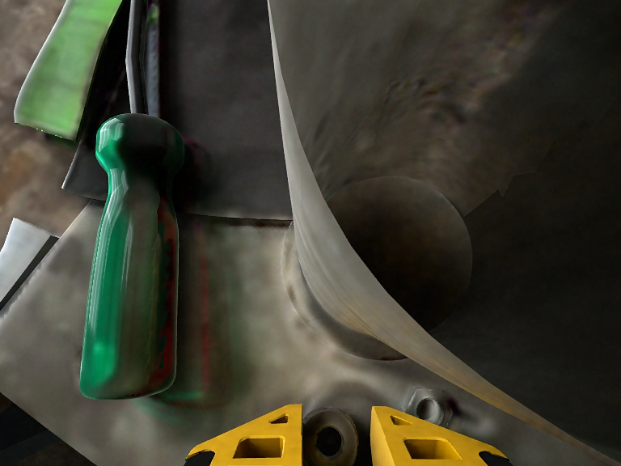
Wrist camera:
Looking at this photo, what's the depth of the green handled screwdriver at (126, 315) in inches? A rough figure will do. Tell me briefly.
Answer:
Approximately 4 in.
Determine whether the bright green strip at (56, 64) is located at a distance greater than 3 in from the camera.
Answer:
yep
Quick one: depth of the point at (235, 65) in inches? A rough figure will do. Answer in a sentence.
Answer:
The camera is 6 in from the point at (235, 65).
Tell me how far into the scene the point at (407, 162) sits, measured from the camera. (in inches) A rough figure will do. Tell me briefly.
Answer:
5 in.
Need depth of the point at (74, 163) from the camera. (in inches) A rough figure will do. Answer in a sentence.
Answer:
The depth is 5 in.
